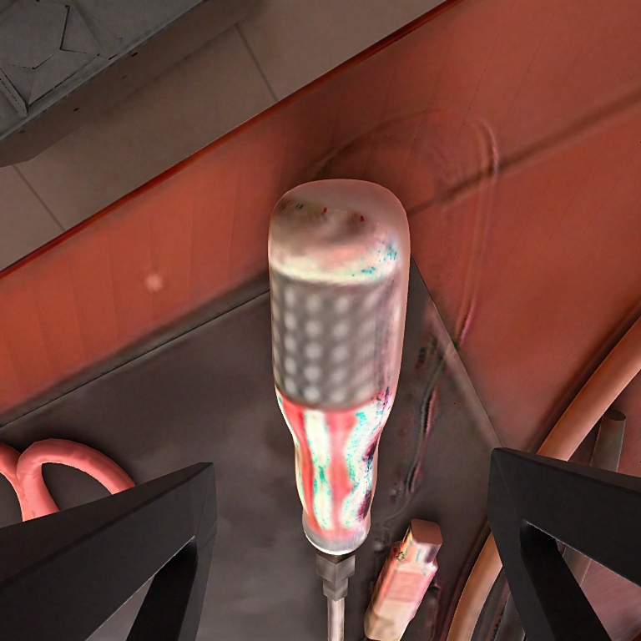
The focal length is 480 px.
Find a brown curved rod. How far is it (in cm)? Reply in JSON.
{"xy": [602, 386], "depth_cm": 14.6}
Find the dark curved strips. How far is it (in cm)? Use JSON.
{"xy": [610, 439], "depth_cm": 15.6}
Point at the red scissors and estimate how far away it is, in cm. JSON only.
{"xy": [26, 470], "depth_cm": 16.4}
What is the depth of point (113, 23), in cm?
53.0
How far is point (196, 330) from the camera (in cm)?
14.8
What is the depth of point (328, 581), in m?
0.179
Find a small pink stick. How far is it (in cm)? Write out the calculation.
Pixel: (415, 567)
Edge pixels: (381, 571), (426, 590)
Apparent span = sqrt((426 - 381)**2 + (590 - 571)**2) = 49 px
Actual span ~ 1.8 cm
Depth = focal length * actual span / apparent span = 480 * 1.8 / 49 = 17.6 cm
